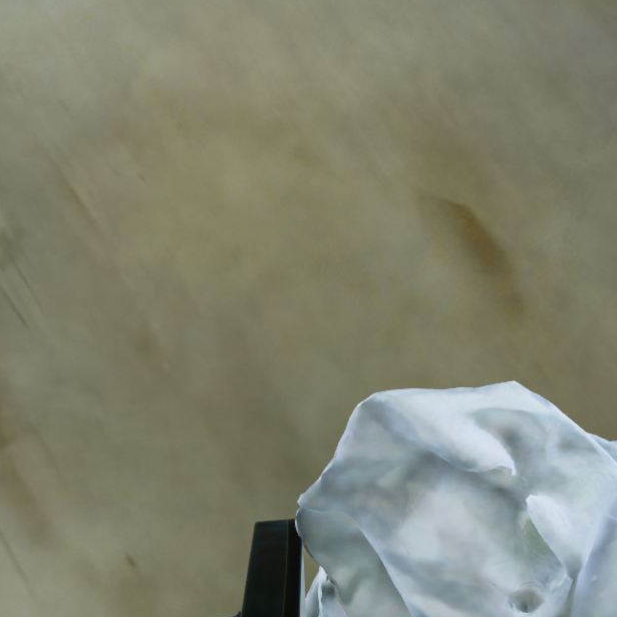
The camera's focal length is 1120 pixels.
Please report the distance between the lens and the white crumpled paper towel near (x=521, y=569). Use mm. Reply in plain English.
Relative to the camera, the white crumpled paper towel near (x=521, y=569) sits at a depth of 129 millimeters.
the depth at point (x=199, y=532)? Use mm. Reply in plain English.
Point (x=199, y=532) has a depth from the camera of 336 millimeters.
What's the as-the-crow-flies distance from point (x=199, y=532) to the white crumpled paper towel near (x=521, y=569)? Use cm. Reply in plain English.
A straight line from point (x=199, y=532) to the white crumpled paper towel near (x=521, y=569) would be 21.8 centimeters long.
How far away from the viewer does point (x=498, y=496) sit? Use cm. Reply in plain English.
The z-distance from the camera to point (x=498, y=496) is 13.3 centimeters.
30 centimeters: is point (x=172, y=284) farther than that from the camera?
Yes
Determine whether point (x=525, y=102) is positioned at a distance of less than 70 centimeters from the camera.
Yes
